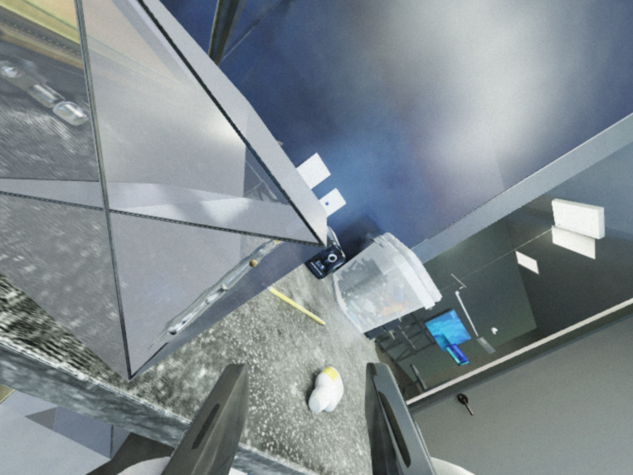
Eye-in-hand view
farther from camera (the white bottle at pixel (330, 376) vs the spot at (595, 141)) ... The spot at (595, 141).
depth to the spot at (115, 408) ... 0.12 metres.
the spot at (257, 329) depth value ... 0.24 metres.
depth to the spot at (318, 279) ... 0.54 metres.
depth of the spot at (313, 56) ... 0.54 metres.
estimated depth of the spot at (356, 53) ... 0.54 metres.
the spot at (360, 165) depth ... 0.67 metres.
